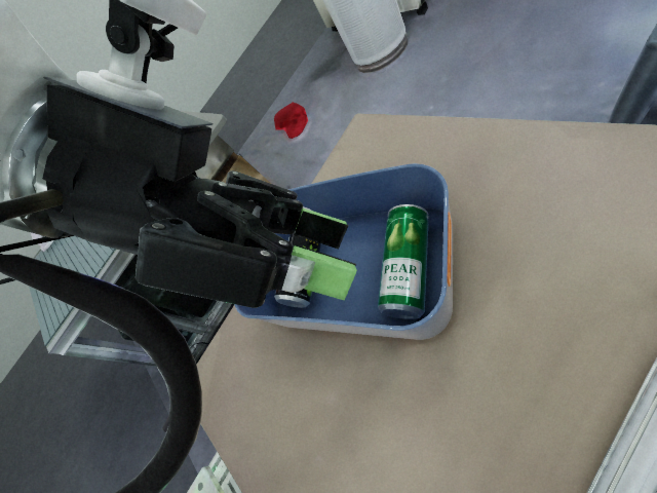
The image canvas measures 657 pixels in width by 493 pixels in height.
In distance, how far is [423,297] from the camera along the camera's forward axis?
32.8cm

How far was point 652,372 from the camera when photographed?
0.22 meters

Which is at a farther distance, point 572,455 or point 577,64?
point 577,64

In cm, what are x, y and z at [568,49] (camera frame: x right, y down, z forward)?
(115.9, -95.0, 143.1)

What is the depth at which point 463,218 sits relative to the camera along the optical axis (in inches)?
14.98

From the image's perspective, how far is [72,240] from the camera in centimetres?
158.4

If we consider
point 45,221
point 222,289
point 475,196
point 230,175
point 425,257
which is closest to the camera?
point 222,289

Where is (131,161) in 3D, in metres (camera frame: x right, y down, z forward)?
(-0.102, -0.044, 0.154)

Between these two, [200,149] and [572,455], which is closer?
[200,149]

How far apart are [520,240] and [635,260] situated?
9.3 cm

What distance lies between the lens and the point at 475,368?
304 mm

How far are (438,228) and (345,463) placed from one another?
0.30 meters

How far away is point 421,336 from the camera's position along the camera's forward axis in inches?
12.41

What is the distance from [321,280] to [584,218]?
314 millimetres

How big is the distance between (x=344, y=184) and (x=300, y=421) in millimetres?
314

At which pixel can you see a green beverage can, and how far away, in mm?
[401, 295], 319 mm

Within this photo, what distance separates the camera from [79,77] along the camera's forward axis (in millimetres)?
146

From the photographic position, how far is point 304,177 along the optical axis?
6.694ft
